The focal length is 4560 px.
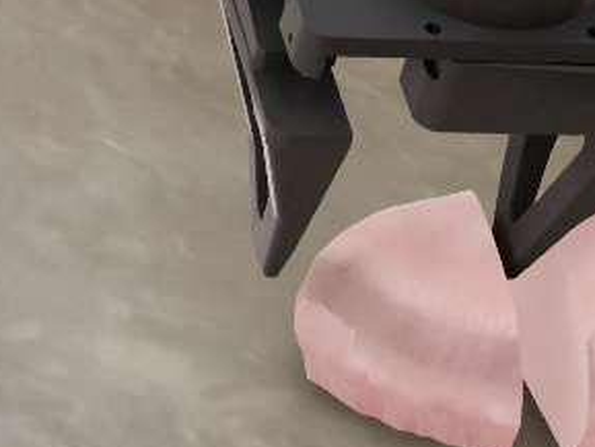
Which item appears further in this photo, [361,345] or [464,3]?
[361,345]

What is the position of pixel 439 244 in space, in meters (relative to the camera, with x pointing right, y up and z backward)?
(0.035, -0.005, -1.139)

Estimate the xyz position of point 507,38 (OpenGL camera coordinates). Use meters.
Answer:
(0.048, 0.043, -1.053)

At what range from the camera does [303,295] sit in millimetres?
1145

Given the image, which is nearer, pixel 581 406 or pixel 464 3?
pixel 464 3

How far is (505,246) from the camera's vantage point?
1.144 metres

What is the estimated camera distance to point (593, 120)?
1.075 metres

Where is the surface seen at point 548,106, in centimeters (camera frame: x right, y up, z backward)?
(5.9, 2.8, -107.0)

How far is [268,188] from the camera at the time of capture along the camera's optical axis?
1120 millimetres

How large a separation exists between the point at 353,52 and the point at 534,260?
0.374ft

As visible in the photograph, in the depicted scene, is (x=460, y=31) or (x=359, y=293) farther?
(x=359, y=293)

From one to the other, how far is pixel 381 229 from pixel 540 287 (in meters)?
0.045

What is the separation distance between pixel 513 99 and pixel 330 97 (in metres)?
0.043

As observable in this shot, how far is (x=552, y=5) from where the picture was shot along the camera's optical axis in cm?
105.4

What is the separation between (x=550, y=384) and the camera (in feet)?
3.769

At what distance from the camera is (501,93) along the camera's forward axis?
1.063m

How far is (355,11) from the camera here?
1.047m

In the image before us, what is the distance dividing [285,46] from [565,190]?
0.087 metres

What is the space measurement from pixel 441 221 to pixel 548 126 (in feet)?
0.259

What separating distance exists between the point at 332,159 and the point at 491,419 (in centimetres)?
9.3

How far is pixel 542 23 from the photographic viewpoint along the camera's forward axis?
105.7 centimetres
